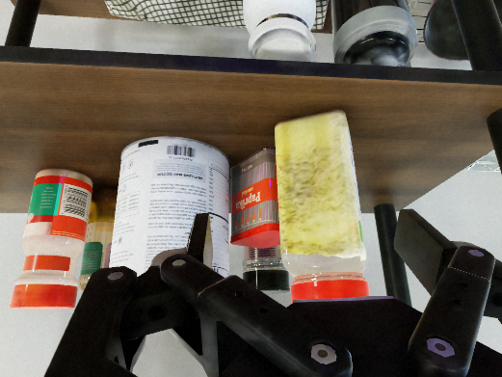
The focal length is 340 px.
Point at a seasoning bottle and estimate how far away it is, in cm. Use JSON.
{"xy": [310, 249], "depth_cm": 23.1}
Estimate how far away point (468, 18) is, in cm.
30.3
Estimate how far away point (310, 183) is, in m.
0.245
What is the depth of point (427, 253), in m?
0.135
